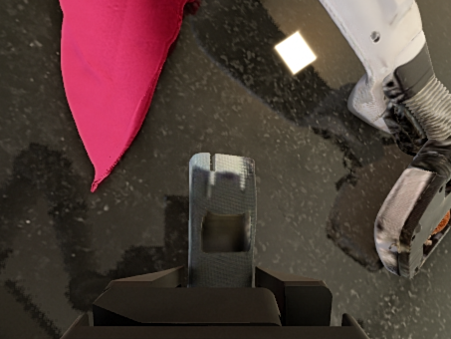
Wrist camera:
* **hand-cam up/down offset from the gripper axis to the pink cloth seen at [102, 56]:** up: 17.1 cm
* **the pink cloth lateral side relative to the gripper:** left
